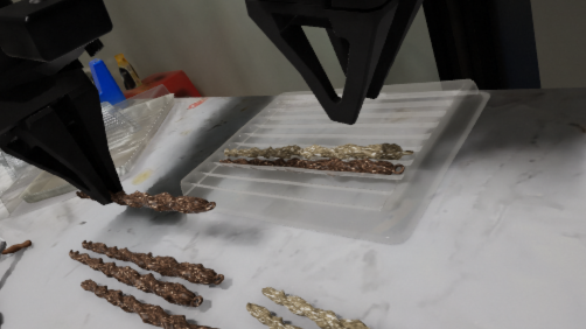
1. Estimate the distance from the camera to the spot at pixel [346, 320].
approx. 19.5 centimetres
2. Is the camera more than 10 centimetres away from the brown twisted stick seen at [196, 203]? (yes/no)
yes
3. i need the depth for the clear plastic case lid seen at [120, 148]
approx. 43.6 centimetres
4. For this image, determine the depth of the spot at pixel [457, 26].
approx. 60.7 centimetres
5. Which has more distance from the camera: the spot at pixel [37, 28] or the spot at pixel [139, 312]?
the spot at pixel [139, 312]
